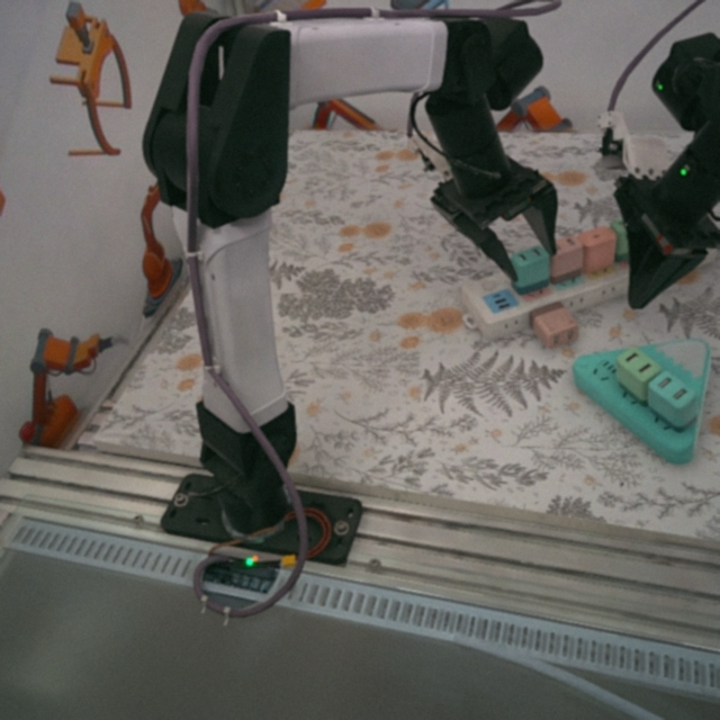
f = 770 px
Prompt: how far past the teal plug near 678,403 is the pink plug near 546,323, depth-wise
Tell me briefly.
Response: by 16.9 centimeters

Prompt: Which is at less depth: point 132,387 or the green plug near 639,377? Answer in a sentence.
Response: The green plug near 639,377 is the nearer one.

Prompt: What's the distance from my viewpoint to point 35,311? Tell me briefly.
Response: 89.5 centimeters from the camera.

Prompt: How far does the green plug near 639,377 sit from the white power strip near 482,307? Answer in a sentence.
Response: They're about 22.6 centimeters apart.

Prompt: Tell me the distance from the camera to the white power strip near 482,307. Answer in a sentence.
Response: The white power strip near 482,307 sits about 90.2 centimeters away.

